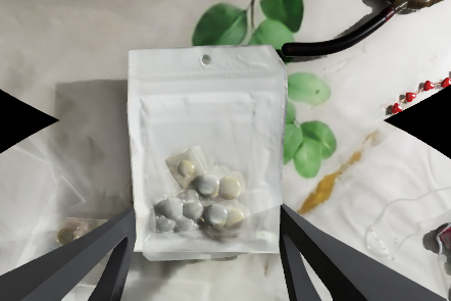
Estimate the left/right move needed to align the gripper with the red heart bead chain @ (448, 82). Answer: 14.1 centimeters right.
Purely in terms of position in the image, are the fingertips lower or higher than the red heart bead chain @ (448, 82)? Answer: Lower.
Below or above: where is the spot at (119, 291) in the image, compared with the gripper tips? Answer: Below.
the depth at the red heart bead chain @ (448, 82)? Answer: About 14.3 centimeters.
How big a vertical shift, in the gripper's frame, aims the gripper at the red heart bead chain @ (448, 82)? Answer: 5.8 centimeters up.
